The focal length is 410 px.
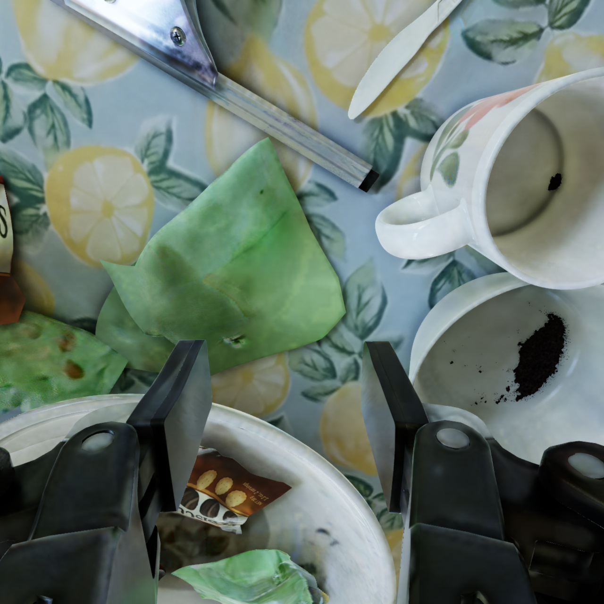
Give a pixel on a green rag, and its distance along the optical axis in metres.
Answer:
(242,252), 0.248 metres

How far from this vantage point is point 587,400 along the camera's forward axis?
10.65 inches

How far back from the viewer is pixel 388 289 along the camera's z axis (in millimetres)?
279

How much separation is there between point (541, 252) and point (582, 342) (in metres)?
0.104

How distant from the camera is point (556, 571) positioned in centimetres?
6.3

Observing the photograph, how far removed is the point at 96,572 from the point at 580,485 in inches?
2.45

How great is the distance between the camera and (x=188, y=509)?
1.027 feet

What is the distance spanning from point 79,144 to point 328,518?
1.036 feet

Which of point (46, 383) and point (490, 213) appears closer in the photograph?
point (490, 213)

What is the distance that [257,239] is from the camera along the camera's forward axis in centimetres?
25.0

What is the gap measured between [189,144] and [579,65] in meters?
0.226

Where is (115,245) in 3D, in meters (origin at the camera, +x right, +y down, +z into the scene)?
(-0.124, -0.038, 0.272)

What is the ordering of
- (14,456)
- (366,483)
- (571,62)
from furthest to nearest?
1. (366,483)
2. (14,456)
3. (571,62)

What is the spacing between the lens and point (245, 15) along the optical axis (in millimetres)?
224

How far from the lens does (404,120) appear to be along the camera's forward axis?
0.241 meters

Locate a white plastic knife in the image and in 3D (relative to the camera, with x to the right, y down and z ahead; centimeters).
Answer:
(376, 78), at (4.2, -12.6, 23.1)

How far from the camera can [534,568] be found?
63mm

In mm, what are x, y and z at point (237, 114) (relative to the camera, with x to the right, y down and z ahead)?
(-38, -109, 238)
